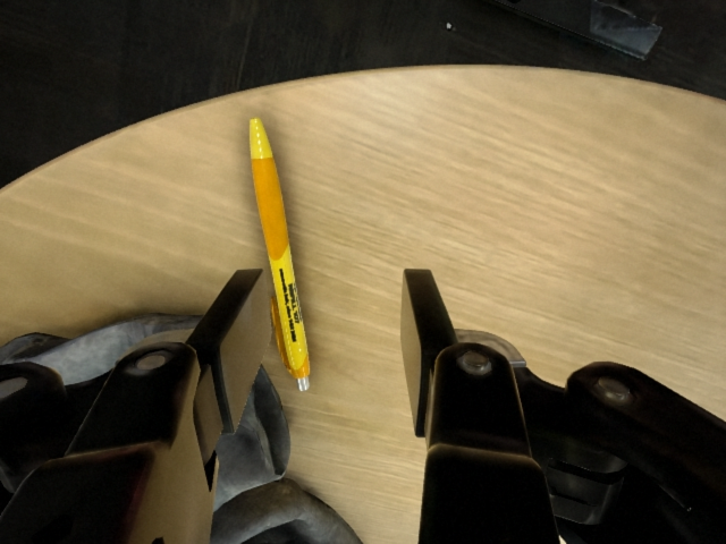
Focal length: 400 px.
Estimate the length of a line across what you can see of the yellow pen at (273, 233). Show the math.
Physical size ≈ 13.6 cm
Endpoints: (254, 117), (299, 389)
Size in the image = √((299 - 254)² + (389 - 117)²) = 276 px
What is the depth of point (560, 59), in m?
0.829
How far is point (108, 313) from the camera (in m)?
0.205
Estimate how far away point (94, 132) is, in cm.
88.1
